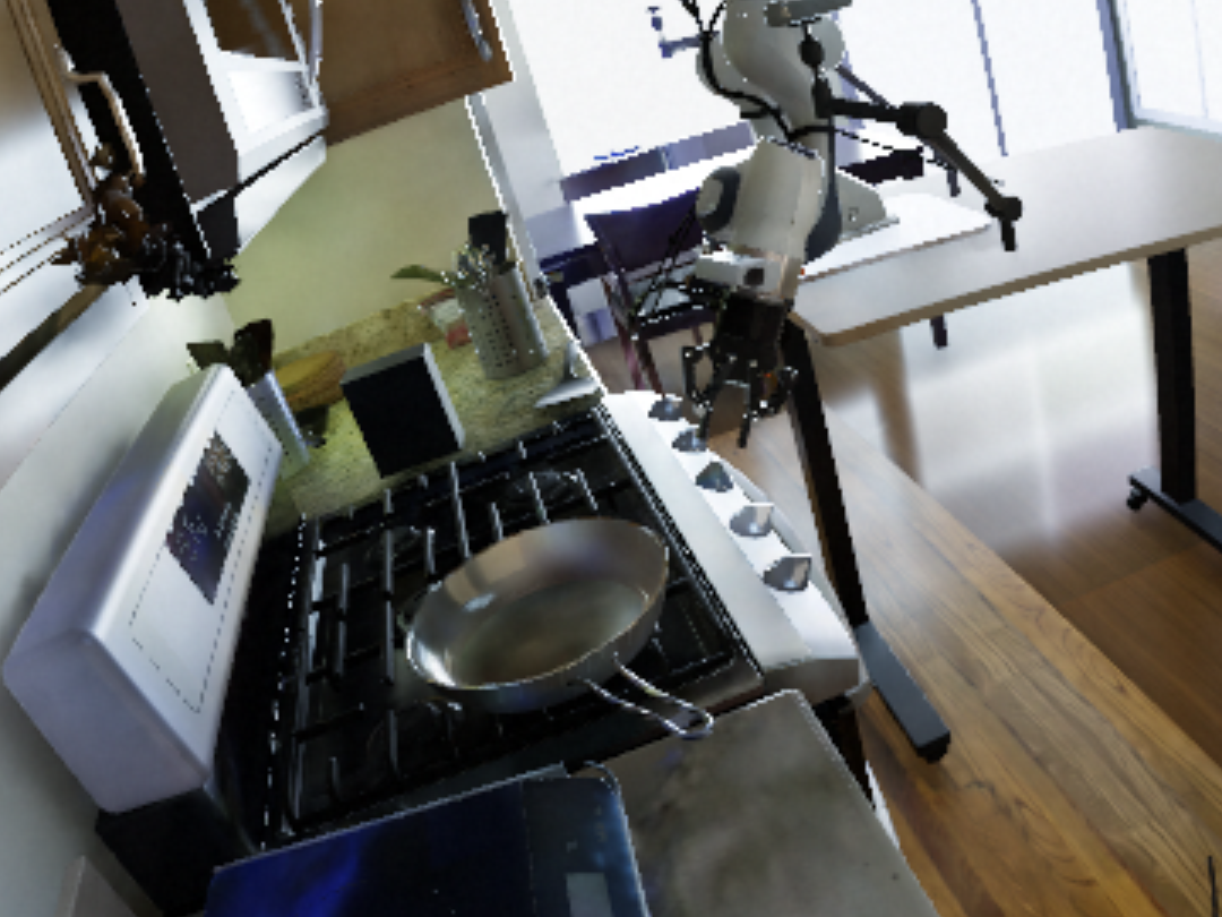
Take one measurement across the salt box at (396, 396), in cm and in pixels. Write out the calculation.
Physical span ≈ 17.8 cm
Edge pixels: (380, 356), (424, 464)
Apparent span = √((424 − 380)² + (464 − 356)²) = 117 px
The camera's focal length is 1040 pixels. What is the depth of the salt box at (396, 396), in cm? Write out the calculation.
Depth = focal length × physical span / apparent span = 1040 × 17.8 / 117 = 158.2 cm
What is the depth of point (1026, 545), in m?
2.554
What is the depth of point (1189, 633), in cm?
212.5
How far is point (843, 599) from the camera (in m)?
2.275
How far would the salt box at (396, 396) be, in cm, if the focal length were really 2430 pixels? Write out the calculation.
Depth = focal length × physical span / apparent span = 2430 × 17.8 / 117 = 369.7 cm
